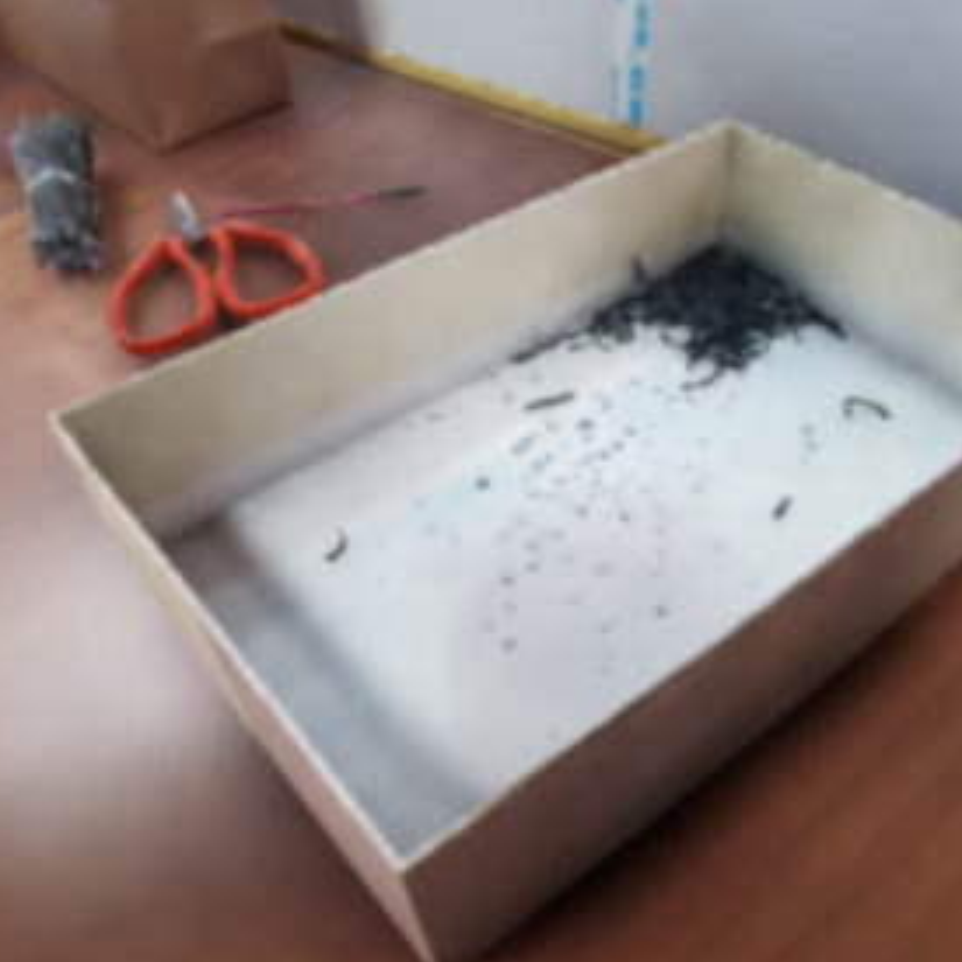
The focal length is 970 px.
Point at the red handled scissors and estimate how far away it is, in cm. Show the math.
Location: (197, 271)
Edges: (116, 292), (284, 234)
Apparent size = √((284 − 116)² + (292 − 234)²) = 178 px
True size ≈ 6.7 cm
Depth = focal length × true size ÷ apparent size = 970 × 6.7 ÷ 178 = 36.5 cm
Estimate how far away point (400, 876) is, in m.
0.16
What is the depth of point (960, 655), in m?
0.26
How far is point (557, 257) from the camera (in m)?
0.32
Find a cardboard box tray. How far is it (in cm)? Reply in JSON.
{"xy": [470, 610], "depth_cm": 26.4}
